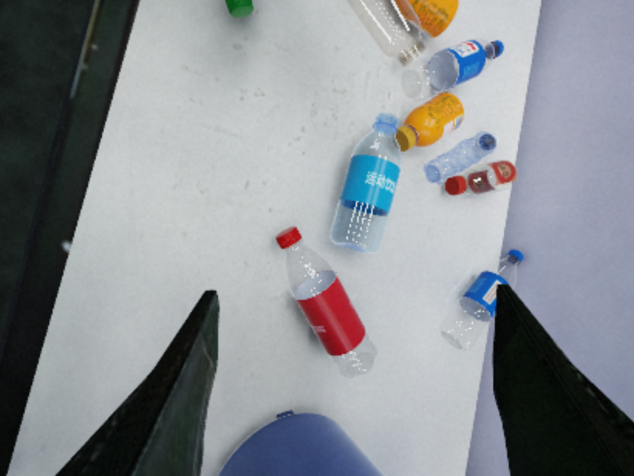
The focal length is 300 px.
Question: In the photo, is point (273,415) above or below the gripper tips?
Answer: below

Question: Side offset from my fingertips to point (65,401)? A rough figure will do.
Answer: 29 cm left

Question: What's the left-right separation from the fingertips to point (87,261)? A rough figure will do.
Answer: 27 cm left

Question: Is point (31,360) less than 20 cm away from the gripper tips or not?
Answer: no

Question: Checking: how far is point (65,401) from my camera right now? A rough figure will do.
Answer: ~31 cm

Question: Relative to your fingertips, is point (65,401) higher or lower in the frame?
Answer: lower

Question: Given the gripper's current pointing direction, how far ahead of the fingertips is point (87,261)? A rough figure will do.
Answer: ~16 cm

